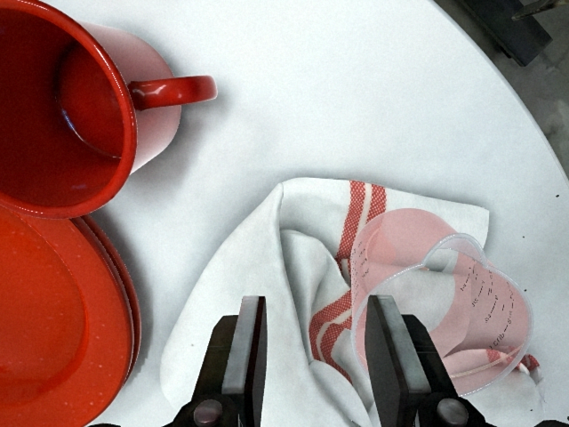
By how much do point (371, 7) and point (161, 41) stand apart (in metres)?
0.121

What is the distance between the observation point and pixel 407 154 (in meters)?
0.237

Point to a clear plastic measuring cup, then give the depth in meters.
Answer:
(475, 357), 0.199 meters

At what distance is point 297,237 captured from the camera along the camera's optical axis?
236mm

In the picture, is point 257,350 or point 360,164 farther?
point 360,164

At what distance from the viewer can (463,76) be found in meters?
0.217

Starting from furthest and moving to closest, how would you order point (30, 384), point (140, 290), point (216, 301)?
point (30, 384) > point (140, 290) > point (216, 301)

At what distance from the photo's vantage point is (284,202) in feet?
0.756

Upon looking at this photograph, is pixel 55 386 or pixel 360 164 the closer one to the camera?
pixel 360 164

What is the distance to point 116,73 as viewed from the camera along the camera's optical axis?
0.152 metres

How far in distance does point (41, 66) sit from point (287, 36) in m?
0.140

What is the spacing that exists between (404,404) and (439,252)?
0.181 meters

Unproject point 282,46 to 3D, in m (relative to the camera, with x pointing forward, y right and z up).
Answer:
(0.218, -0.001, 0.096)

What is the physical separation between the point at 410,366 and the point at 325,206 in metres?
0.165

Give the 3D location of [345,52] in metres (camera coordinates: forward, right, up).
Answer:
(0.217, 0.035, 0.093)

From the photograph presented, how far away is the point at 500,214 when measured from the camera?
9.74 inches

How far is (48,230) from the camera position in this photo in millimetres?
243

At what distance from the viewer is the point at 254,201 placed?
256 millimetres
